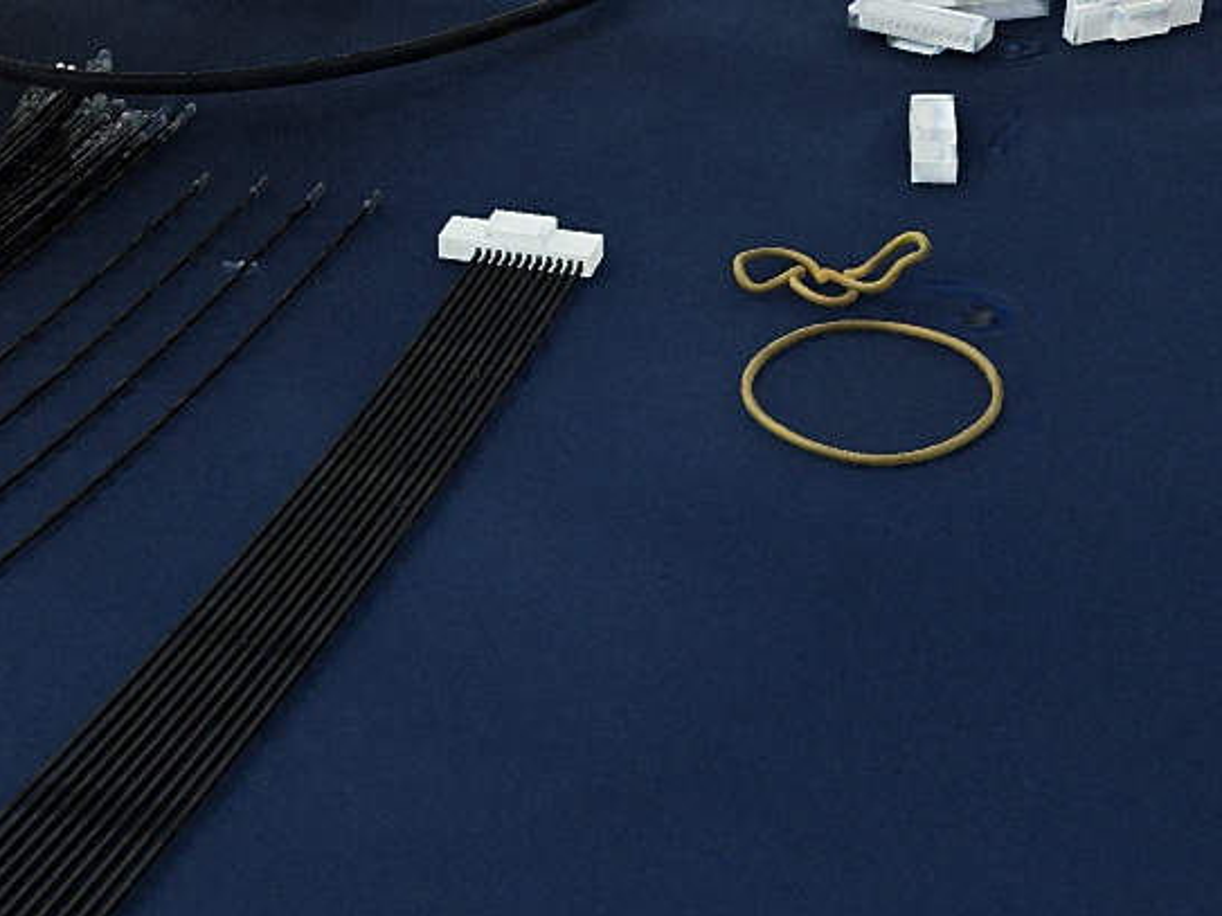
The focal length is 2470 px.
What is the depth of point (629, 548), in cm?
38.0
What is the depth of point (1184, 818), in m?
0.323
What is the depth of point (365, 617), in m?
0.370
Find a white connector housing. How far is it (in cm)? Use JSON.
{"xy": [874, 14], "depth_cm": 51.8}
